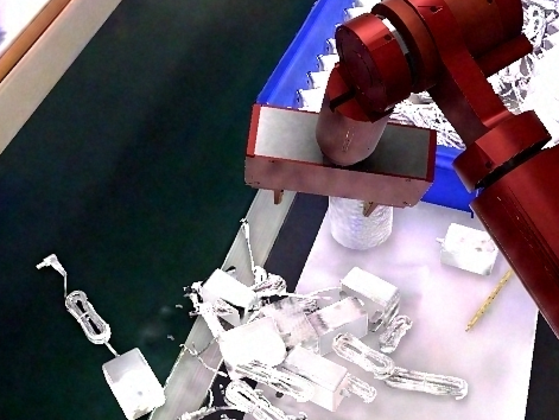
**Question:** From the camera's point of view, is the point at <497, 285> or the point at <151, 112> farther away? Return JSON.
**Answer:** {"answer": "point at <151, 112>"}

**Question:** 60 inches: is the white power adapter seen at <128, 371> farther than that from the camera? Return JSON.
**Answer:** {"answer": false}

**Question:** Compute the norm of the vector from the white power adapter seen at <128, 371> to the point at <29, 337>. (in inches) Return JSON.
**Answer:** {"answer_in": 4.9}

